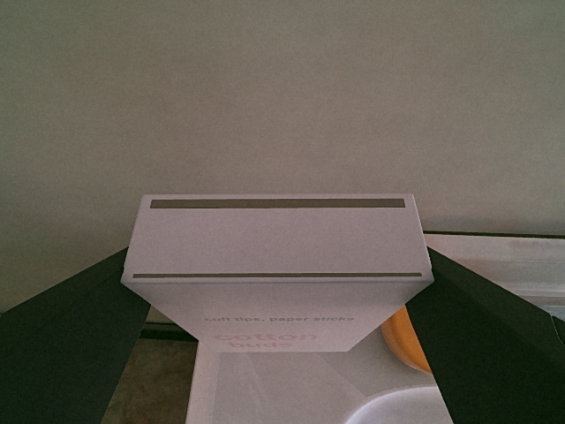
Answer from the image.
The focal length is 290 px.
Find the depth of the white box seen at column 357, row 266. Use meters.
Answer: It's about 0.065 m away.
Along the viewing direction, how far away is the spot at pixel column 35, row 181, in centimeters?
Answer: That's 19.1 cm.
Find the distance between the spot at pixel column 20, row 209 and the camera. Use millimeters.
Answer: 231 mm from the camera.
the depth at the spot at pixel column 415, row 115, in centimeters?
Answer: About 12.9 cm from the camera.
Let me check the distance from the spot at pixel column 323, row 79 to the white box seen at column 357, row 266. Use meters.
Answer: It comes to 0.082 m.
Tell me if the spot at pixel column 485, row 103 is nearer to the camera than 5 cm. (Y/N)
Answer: N
